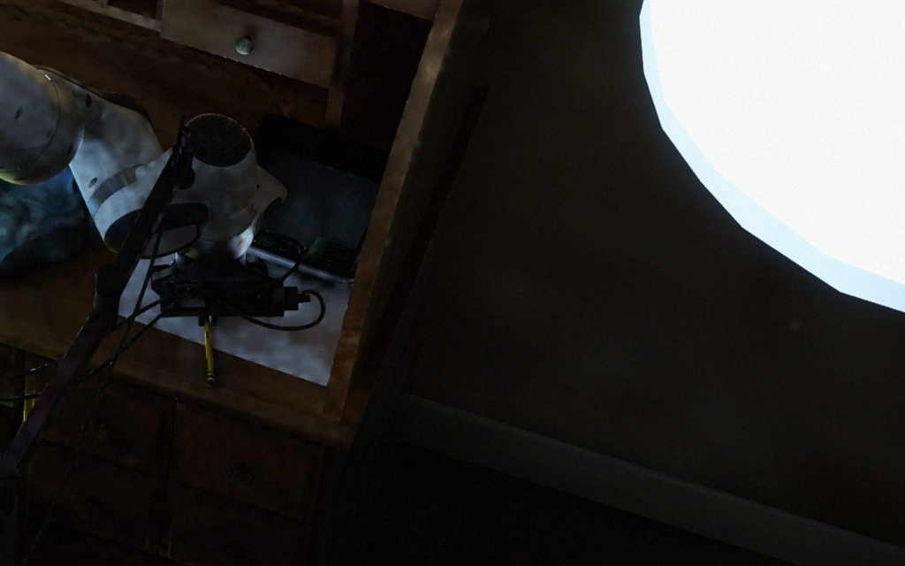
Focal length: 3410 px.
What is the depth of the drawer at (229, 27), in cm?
384.3
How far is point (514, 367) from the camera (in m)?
4.542
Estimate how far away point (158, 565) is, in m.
4.040
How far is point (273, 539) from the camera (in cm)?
392.4
